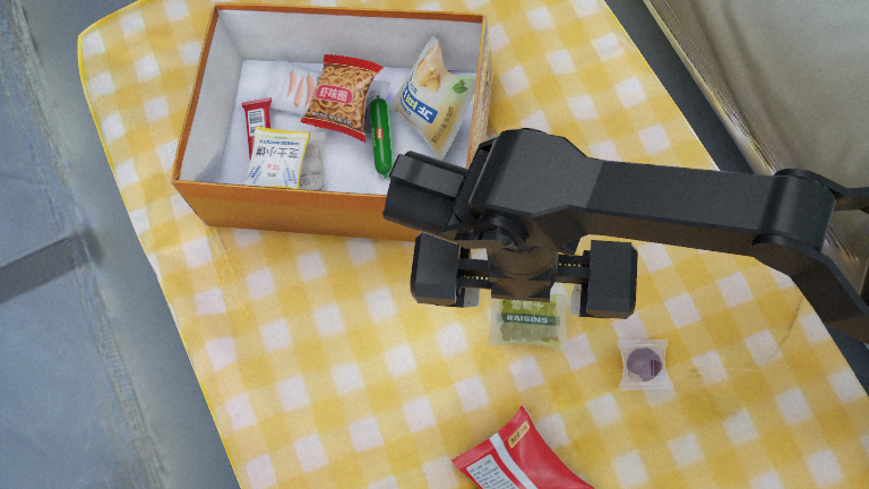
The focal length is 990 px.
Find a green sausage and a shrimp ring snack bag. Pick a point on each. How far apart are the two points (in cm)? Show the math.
Green sausage: pixel (388, 160), depth ≈ 102.4 cm
Shrimp ring snack bag: pixel (346, 101), depth ≈ 101.2 cm
Gap in the image plane ≈ 7.3 cm
Depth gap = 102.4 − 101.2 = 1.2 cm
Straight-line distance = √(gap in the image plane² + depth gap²) = √(7.3² + 1.2²) = 7.4 cm
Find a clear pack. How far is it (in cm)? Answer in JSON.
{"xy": [644, 369], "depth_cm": 90.6}
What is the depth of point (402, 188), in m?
0.731
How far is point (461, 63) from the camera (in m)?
1.063
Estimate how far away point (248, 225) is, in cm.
102.7
